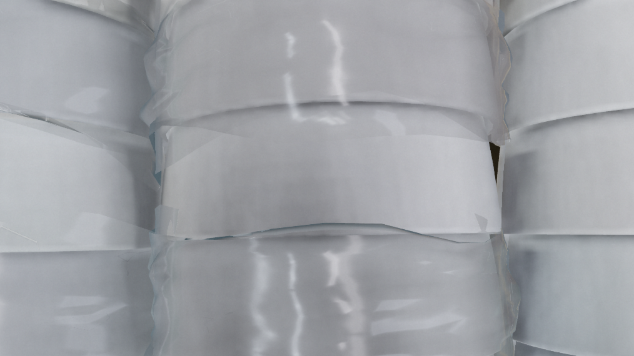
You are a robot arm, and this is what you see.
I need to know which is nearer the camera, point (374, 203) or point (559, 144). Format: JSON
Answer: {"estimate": "point (374, 203)"}
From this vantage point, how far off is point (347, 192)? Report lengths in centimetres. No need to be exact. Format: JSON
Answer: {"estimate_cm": 16}
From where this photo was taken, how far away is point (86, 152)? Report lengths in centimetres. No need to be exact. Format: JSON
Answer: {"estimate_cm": 18}
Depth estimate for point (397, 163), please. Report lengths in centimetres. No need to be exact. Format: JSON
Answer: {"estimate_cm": 16}
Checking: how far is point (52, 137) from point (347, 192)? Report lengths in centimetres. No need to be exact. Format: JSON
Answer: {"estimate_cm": 9}
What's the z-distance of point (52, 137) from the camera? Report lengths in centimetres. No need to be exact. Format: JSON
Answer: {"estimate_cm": 18}
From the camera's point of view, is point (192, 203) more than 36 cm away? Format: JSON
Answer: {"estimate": false}
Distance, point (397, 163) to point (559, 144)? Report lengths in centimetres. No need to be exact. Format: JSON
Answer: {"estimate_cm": 6}
